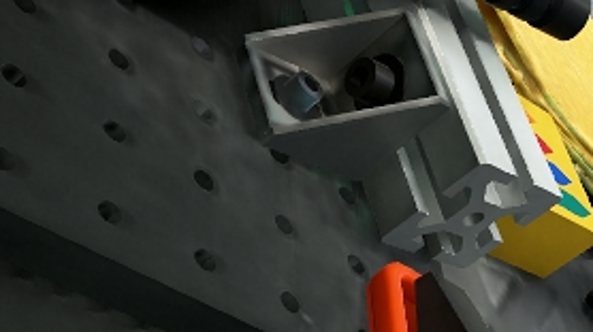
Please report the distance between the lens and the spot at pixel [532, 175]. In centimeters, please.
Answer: 32.1cm, roughly.
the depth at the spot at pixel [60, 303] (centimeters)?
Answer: Looks like 24.4cm.
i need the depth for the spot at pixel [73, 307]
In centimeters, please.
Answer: That's 24.6cm.
